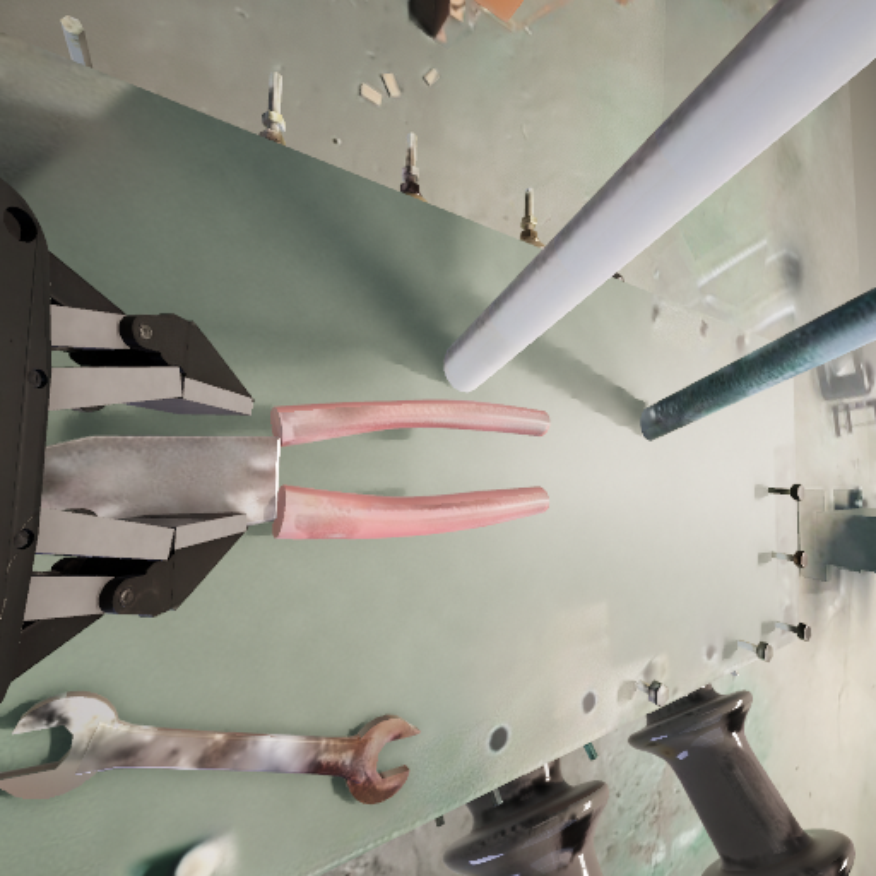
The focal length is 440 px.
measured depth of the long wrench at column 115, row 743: 174 mm
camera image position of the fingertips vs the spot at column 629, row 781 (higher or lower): Higher
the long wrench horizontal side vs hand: Left
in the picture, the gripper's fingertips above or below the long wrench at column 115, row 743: Above
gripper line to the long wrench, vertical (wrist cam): Down: 111 mm
